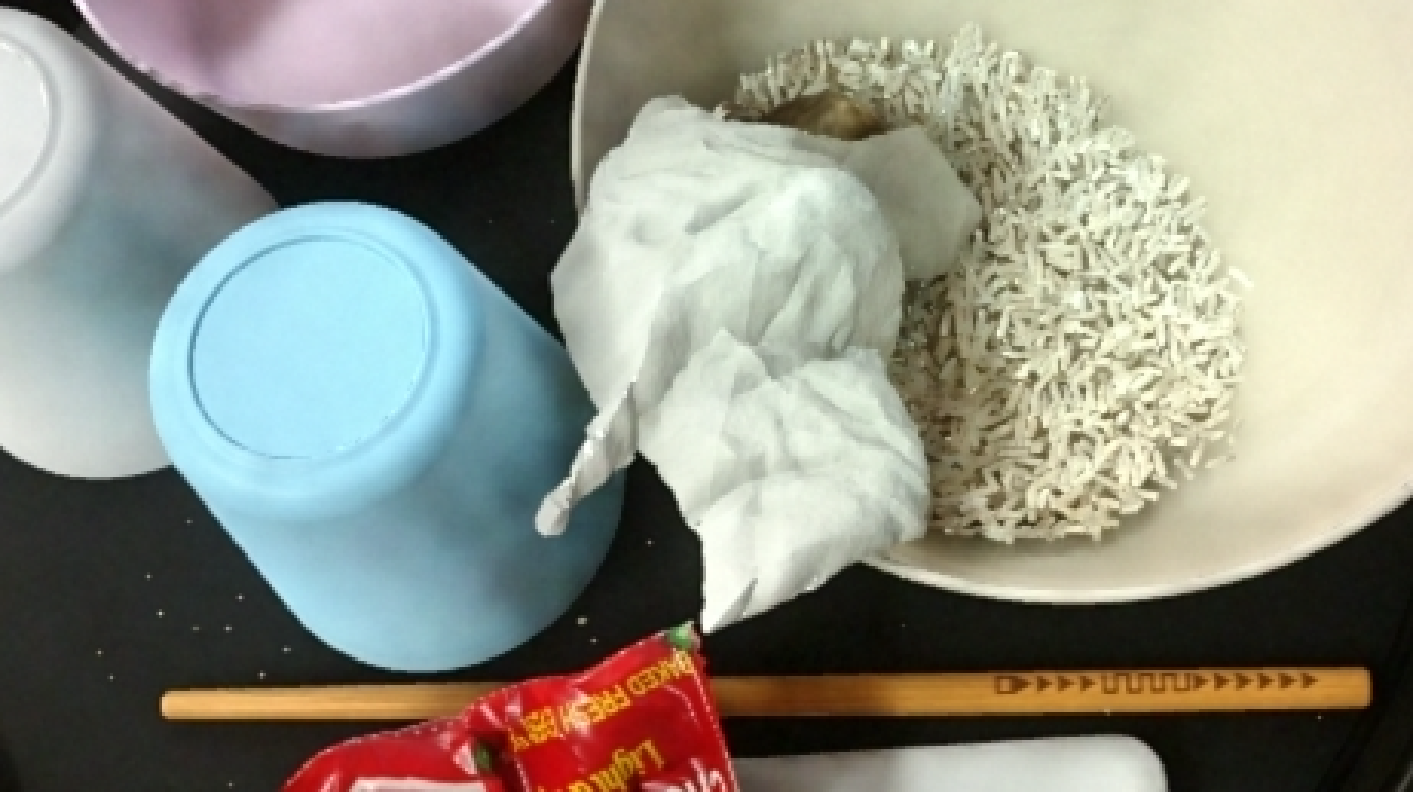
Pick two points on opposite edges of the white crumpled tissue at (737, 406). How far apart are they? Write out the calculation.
Physical size: about 8.9 cm
Opposite edges: (705, 589), (786, 128)
Size in the image = sqrt((786 - 705)^2 + (589 - 128)^2) = 468 px
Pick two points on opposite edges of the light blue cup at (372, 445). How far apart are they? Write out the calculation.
Physical size: about 6.5 cm
Opposite edges: (254, 565), (516, 302)
Size in the image = sqrt((516 - 254)^2 + (565 - 302)^2) = 371 px
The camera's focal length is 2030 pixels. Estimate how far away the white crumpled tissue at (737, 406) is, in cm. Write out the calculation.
Distance = focal length * physical size / size in the image = 2030 * 8.9 / 468 = 38.6 cm
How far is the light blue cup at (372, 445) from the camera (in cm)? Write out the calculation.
Distance = focal length * physical size / size in the image = 2030 * 6.5 / 371 = 35.6 cm
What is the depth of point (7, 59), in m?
0.369
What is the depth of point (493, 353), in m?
0.352
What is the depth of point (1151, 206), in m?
0.424
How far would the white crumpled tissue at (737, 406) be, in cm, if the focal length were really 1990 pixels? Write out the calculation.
Distance = focal length * physical size / size in the image = 1990 * 8.9 / 468 = 37.8 cm
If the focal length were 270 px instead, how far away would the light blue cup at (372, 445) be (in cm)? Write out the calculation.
Distance = focal length * physical size / size in the image = 270 * 6.5 / 371 = 4.7 cm
